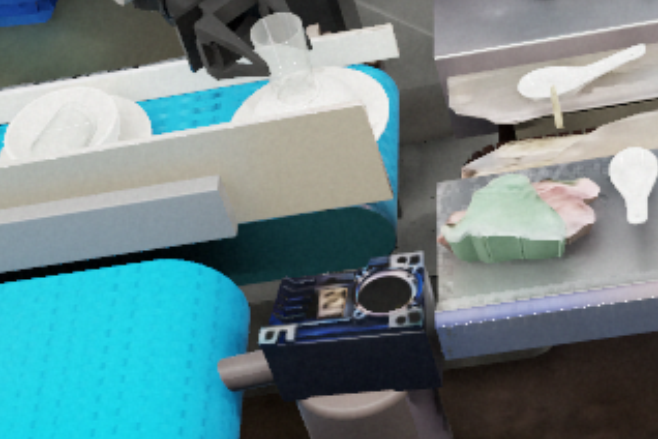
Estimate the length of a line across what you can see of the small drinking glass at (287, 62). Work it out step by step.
True size ≈ 7.4 cm
Edges: (271, 14), (297, 92)
Apparent size = √((297 - 271)² + (92 - 14)²) = 82 px
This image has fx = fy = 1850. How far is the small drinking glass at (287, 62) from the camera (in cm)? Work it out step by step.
Depth = focal length · true size / apparent size = 1850 · 7.4 / 82 = 167.0 cm
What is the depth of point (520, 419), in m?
2.58
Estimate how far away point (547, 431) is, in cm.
255.5
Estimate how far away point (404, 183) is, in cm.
261.3
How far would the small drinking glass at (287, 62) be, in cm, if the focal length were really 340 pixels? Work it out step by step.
Depth = focal length · true size / apparent size = 340 · 7.4 / 82 = 30.7 cm
